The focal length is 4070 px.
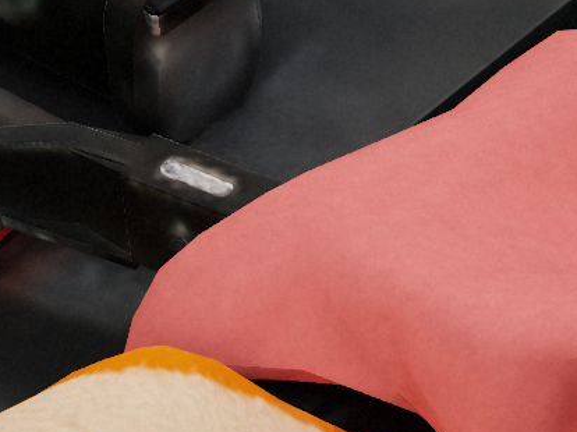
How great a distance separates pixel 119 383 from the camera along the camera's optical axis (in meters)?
0.575

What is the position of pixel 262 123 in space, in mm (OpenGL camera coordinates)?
(-6, 22, -976)

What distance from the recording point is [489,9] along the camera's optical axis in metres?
1.006

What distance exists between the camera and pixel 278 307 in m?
0.590

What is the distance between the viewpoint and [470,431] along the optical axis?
570 mm

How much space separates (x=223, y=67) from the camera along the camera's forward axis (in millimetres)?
969

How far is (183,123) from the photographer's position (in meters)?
0.966

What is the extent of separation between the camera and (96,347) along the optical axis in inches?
36.12

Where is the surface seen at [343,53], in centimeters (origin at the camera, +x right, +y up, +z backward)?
(1.3, 4.0, -99.5)

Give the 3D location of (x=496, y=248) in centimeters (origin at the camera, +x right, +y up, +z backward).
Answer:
(3.1, -0.5, -59.5)

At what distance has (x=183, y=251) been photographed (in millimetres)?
606

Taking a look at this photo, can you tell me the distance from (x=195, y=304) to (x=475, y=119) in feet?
0.178

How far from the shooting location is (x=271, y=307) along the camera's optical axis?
0.590 metres
